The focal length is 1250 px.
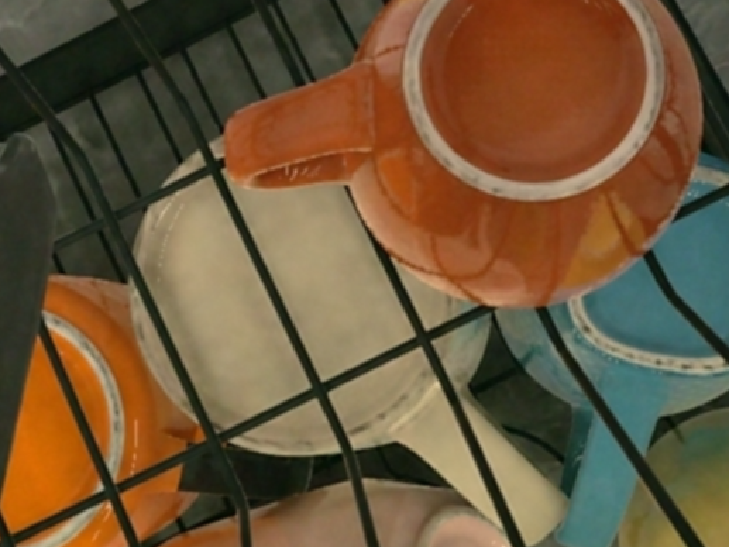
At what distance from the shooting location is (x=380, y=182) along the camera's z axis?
8.04 inches

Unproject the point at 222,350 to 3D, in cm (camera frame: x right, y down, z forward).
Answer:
(-3.1, 1.7, 27.4)

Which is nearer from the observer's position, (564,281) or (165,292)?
(564,281)

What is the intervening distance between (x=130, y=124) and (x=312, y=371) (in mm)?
234

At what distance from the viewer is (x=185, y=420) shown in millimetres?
361

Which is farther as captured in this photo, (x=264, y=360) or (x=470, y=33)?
(x=264, y=360)

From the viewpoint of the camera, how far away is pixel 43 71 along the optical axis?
1.259ft

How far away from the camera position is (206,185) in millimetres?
276

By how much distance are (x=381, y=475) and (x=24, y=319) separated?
0.300 metres

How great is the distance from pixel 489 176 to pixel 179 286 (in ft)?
0.369

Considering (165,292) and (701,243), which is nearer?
(165,292)

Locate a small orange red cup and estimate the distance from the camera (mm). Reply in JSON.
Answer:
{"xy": [532, 59], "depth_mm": 185}

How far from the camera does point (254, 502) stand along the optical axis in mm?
411

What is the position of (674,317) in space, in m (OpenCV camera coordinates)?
(0.074, 0.010, 0.301)

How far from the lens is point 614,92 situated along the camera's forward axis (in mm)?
183

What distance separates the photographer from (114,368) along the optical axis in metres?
0.329

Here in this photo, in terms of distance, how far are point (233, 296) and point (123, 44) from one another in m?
0.152

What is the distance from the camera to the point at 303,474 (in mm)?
370
